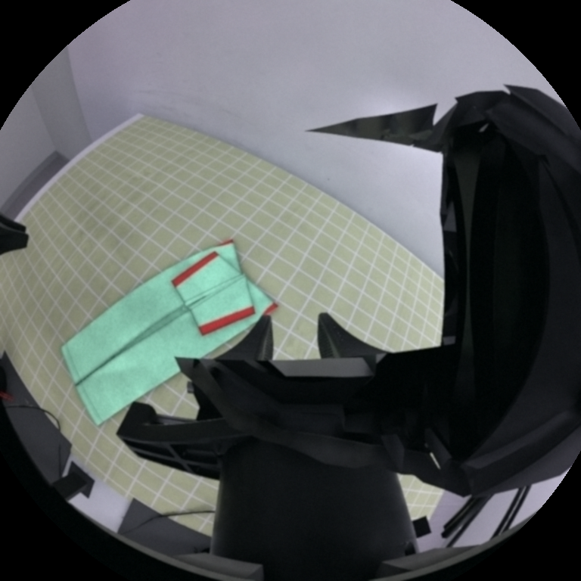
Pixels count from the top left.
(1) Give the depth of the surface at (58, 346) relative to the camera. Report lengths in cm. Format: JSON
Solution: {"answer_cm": 26.2}
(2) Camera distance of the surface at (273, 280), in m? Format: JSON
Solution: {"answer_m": 0.422}
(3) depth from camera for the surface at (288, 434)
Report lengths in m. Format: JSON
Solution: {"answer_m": 0.015}
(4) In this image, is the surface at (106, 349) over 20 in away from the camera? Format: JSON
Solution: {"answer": false}
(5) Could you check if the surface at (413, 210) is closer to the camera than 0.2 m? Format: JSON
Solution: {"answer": false}
